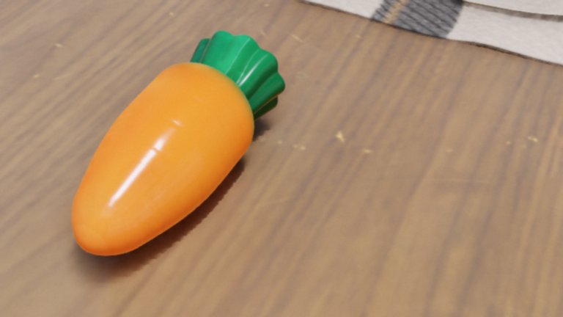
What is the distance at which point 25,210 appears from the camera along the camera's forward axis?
21.9 centimetres

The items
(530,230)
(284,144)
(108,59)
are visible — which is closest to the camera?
(530,230)

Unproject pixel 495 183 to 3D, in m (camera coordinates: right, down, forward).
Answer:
(0.076, 0.009, 0.237)

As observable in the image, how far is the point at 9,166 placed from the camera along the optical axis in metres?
0.234

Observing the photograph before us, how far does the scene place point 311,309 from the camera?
0.644ft

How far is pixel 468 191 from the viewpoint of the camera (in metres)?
0.233

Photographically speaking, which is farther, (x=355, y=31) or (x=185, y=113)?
(x=355, y=31)

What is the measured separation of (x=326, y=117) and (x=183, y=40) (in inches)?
3.07

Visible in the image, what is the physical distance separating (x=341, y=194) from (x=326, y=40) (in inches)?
3.69

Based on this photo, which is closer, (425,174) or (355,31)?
(425,174)

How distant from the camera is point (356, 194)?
0.231 meters

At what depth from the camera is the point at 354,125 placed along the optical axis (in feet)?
0.842

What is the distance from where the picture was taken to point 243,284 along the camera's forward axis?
7.94 inches

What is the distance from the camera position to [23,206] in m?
0.221

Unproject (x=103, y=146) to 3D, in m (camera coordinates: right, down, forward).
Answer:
(-0.052, -0.004, 0.196)

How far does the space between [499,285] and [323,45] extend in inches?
5.33

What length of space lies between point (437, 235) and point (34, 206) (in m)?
0.133
